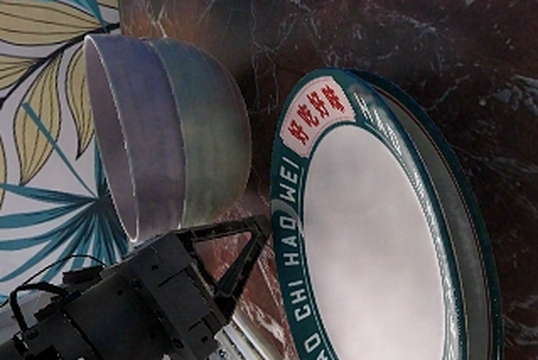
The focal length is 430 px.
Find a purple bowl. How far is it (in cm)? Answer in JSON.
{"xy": [142, 102], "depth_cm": 26.8}
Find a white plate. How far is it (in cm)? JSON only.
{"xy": [339, 195], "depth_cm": 24.2}
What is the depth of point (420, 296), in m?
0.180
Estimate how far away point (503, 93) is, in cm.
17.2
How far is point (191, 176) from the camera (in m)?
0.292
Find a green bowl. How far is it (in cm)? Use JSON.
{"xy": [221, 159], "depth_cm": 30.2}
